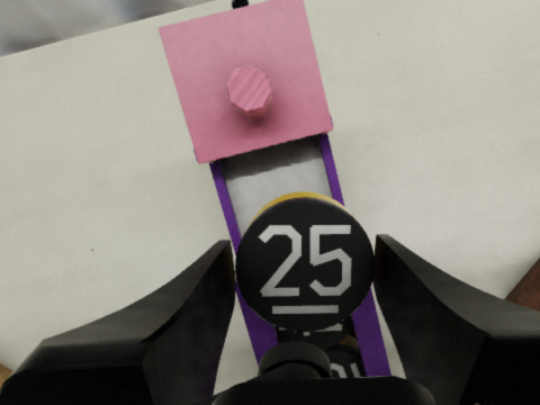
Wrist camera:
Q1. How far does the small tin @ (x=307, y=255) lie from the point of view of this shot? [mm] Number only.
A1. 114

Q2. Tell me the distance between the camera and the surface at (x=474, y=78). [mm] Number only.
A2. 273

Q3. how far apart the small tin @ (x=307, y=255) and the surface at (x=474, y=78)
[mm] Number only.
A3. 265

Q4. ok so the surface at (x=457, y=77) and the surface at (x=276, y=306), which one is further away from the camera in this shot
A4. surface at (x=457, y=77)

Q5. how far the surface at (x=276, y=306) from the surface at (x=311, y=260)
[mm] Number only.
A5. 21

